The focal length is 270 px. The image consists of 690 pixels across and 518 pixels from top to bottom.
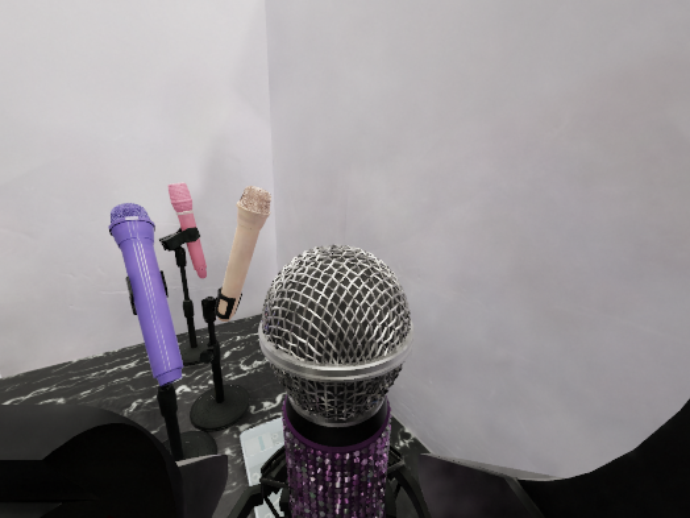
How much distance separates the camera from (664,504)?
36 mm

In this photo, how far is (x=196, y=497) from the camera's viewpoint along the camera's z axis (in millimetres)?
84

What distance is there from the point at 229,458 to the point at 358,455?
47.5 centimetres

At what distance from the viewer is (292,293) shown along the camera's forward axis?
0.075m

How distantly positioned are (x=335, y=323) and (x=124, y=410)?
2.214 ft

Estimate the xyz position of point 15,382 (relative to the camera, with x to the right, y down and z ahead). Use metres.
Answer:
(-0.745, 0.284, 0.548)

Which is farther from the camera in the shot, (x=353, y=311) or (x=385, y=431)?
(x=385, y=431)

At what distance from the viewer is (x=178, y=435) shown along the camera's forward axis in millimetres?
386

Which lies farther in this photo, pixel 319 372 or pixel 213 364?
pixel 213 364

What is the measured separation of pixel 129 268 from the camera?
0.305m

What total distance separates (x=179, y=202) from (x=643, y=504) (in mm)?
699

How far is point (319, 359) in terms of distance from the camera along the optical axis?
70mm

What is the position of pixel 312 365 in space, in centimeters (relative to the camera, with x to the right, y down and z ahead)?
(-0.9, 2.8, 6.8)

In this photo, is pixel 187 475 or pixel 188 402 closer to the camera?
pixel 187 475

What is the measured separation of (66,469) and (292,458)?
0.097 m

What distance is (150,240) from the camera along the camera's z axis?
33.2cm

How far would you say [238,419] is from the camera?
487 mm
